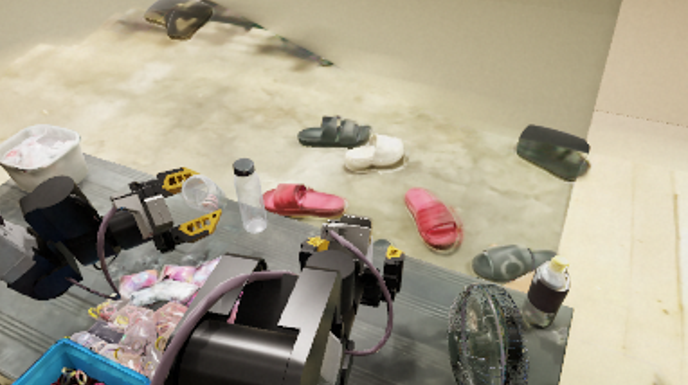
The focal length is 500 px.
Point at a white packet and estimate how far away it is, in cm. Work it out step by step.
Pixel: (135, 299)
Edge pixels: (129, 296), (196, 290)
Apparent size = sqrt((196 - 129)^2 + (296 - 290)^2) = 67 px
Real size ≈ 11.1 cm
Depth = focal length * real size / apparent size = 500 * 11.1 / 67 = 82.8 cm
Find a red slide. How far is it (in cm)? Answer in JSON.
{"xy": [418, 200], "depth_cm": 158.2}
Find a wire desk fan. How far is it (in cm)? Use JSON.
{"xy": [496, 348], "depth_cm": 61.7}
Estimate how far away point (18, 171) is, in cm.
97.9
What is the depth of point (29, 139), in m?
1.039
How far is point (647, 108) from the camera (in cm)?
187.8
